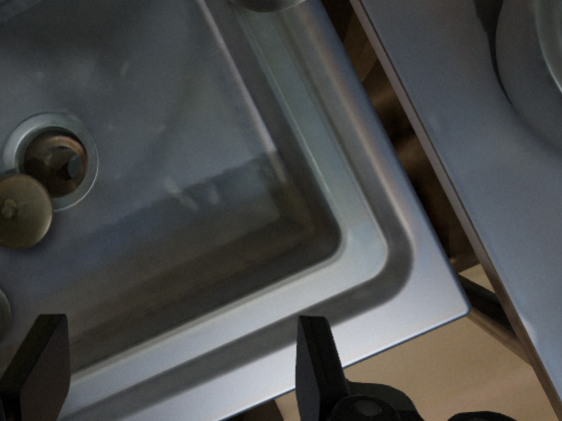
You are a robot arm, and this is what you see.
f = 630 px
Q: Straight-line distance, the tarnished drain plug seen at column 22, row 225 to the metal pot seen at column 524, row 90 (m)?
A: ~0.516 meters
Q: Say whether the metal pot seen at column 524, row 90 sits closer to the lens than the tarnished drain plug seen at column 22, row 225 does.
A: Yes
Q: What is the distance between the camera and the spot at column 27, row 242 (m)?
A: Looks like 0.673 meters.
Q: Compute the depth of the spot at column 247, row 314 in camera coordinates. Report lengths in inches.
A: Around 18.2 inches.
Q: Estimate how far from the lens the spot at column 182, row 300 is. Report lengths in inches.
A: It's 24.1 inches away.
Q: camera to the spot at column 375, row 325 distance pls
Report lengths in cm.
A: About 45.5 centimeters from the camera.
